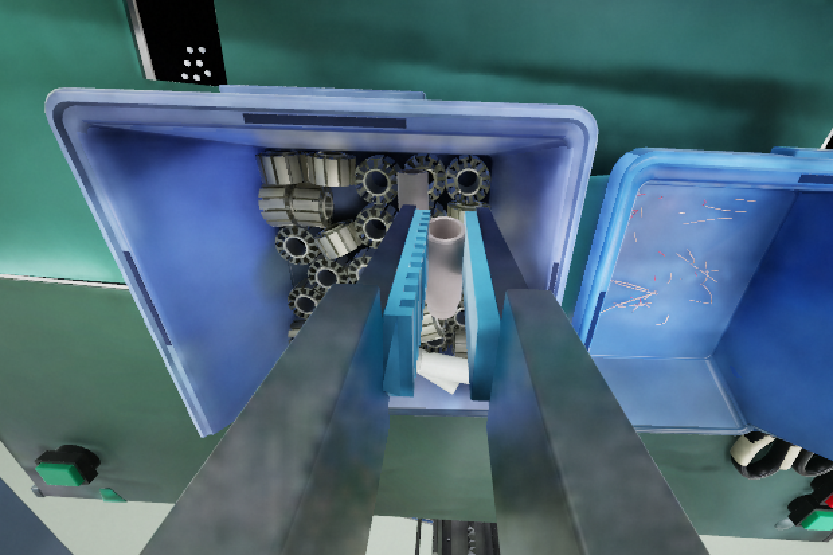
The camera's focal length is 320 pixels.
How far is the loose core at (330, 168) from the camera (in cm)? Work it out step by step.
Real size ≈ 1.7 cm
Endpoints: (307, 168), (355, 168)
Apparent size = 355 - 307 = 48 px
Distance from the camera = focal length × real size / apparent size = 320 × 1.7 / 48 = 11.3 cm
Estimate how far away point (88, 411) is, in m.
0.199
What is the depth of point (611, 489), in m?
0.020
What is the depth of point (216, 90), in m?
0.121
